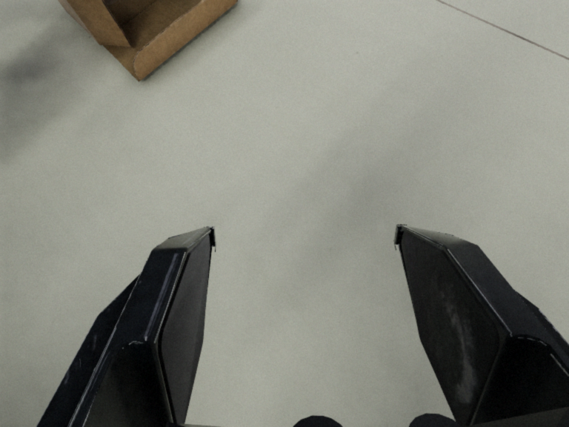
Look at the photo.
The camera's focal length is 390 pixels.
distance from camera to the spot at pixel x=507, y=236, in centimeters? 20.1 centimetres
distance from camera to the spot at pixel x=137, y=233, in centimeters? 24.7 centimetres
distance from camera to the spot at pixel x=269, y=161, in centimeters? 24.8 centimetres
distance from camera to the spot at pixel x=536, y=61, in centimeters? 23.7 centimetres
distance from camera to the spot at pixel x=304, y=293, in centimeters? 21.1 centimetres
